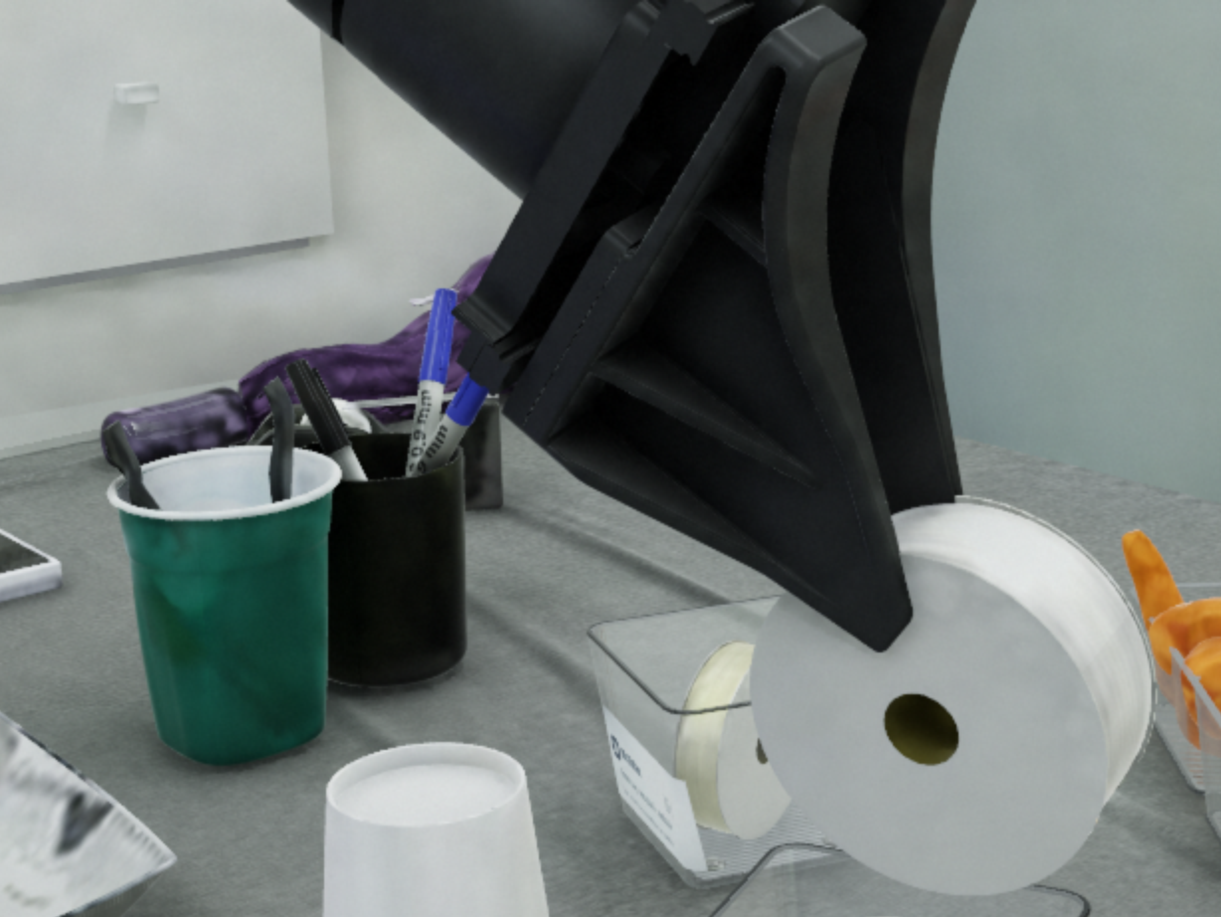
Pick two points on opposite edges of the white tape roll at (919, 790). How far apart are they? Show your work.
True size ≈ 8.1 cm
Opposite edges: (803, 815), (1119, 589)
Size in the image = √((1119 - 803)² + (815 - 589)²) = 388 px
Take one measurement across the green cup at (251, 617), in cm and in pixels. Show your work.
True size ≈ 14.3 cm
Opposite edges: (216, 447), (280, 753)
Size in the image = √((280 - 216)² + (753 - 447)²) = 313 px
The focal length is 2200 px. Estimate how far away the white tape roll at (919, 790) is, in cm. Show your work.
Distance from the camera = focal length · true size / size in the image = 2200 · 8.1 / 388 = 45.9 cm
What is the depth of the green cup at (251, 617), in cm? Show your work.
Distance from the camera = focal length · true size / size in the image = 2200 · 14.3 / 313 = 100.5 cm
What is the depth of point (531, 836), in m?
0.659
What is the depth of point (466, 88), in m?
0.407
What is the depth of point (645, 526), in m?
1.262
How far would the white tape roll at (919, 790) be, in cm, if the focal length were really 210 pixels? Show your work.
Distance from the camera = focal length · true size / size in the image = 210 · 8.1 / 388 = 4.4 cm
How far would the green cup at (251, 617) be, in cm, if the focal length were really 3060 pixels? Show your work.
Distance from the camera = focal length · true size / size in the image = 3060 · 14.3 / 313 = 139.8 cm
